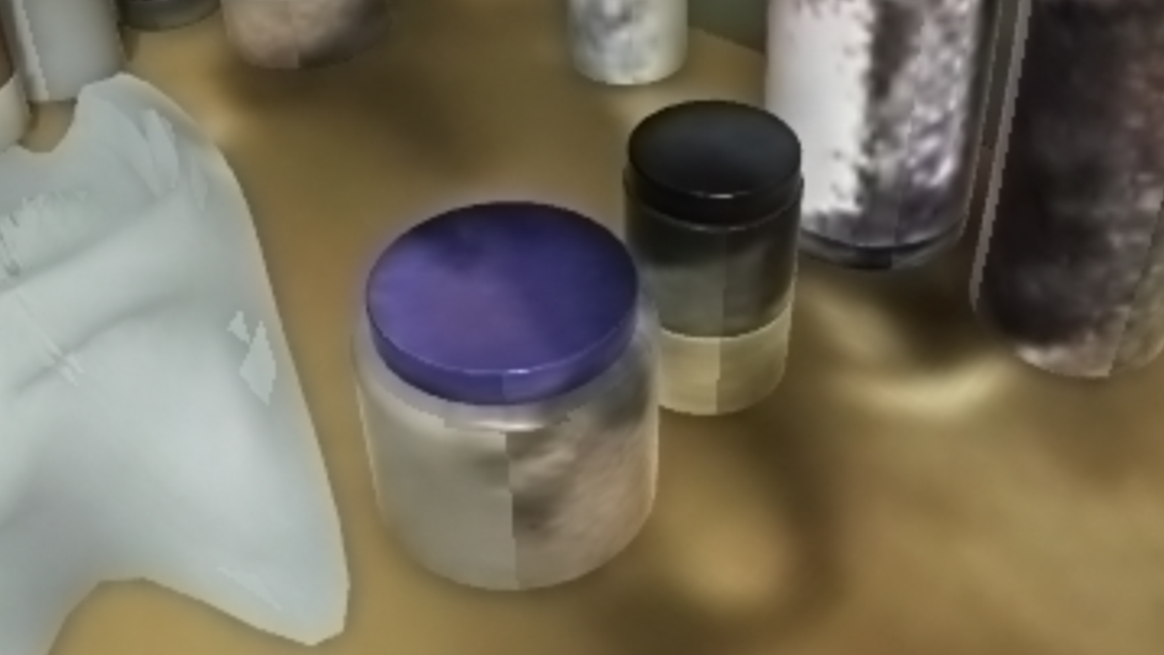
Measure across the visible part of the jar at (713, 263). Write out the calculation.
Actual span ≈ 9.7 cm
Edge pixels: (713, 100), (713, 415)
Span in pixels = 415 − 100 = 315 px
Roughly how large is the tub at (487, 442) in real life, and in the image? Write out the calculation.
Actual span ≈ 10.8 cm
Edge pixels: (505, 201), (505, 590)
Span in pixels = 590 − 201 = 389 px
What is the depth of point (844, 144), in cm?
40.1
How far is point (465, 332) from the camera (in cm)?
30.6
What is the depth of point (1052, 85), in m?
0.330
